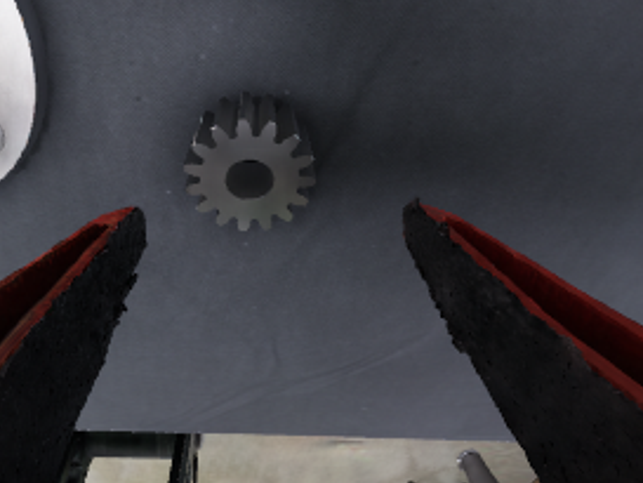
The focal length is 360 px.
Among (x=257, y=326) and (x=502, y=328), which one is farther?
(x=257, y=326)

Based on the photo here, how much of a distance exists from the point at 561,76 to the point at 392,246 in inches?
3.54

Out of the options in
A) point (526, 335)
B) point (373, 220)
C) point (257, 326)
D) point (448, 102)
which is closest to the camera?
point (526, 335)

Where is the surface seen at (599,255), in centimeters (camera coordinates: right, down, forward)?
(12.2, 0.0, 19.7)

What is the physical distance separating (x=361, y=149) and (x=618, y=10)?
0.09 meters

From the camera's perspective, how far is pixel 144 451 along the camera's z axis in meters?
0.53

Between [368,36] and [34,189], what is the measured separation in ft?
0.46

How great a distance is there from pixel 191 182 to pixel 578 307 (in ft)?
0.31

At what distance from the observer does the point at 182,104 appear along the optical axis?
11.3cm

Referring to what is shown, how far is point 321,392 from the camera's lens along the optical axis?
0.25 m

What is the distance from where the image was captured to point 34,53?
8.7 centimetres

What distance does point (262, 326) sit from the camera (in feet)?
0.66

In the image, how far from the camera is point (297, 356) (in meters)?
0.22

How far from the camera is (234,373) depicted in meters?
0.23

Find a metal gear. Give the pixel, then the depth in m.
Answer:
(283, 184), 0.113 m

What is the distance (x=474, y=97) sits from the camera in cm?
13.0

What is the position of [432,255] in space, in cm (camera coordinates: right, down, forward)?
(2.1, 0.1, 8.1)

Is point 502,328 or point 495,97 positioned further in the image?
point 495,97
